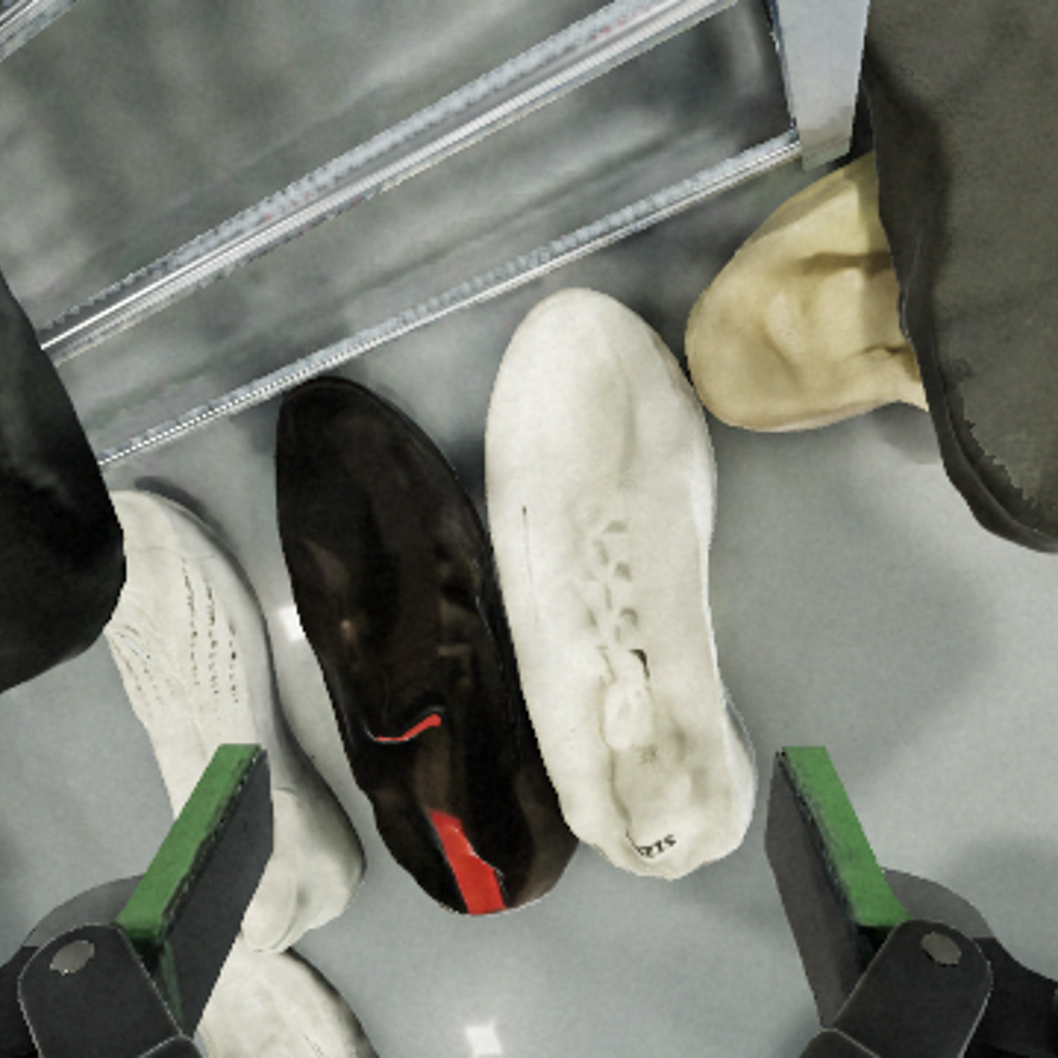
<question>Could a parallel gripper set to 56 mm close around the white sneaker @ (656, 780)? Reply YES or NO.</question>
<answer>NO</answer>
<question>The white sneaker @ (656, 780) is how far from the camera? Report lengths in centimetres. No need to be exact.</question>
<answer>Approximately 35 cm.</answer>
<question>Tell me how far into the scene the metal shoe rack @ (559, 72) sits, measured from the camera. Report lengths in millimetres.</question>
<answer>148 mm.</answer>
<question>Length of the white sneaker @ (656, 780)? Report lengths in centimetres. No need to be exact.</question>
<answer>around 25 cm</answer>
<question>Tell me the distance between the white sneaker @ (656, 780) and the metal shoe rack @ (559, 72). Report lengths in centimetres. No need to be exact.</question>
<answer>Best guess: 28 cm.</answer>
